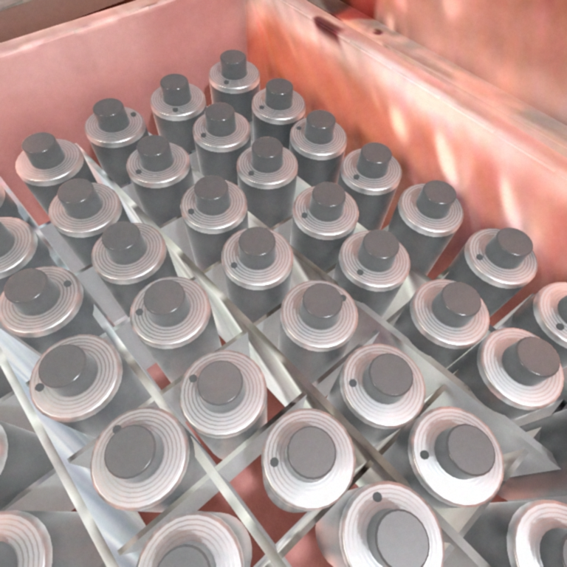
Relative to the camera, the point at (x=422, y=193) sits at a depth of 19 centimetres.
For the point at (x=548, y=271) versus the point at (x=353, y=370), the deeper object is the point at (x=548, y=271).
From the viewpoint, the point at (x=362, y=389) is farther than the point at (x=149, y=473) by approximately 2 centimetres.
The point at (x=206, y=395) sits 14 centimetres from the camera.
The estimated distance from the point at (x=548, y=271) to the point at (x=206, y=395) is 17 centimetres.
Relative to the camera, the point at (x=103, y=63) sits at a depth of 23 centimetres.
Between the point at (x=353, y=370) and the point at (x=149, y=473), the distance is 8 centimetres.
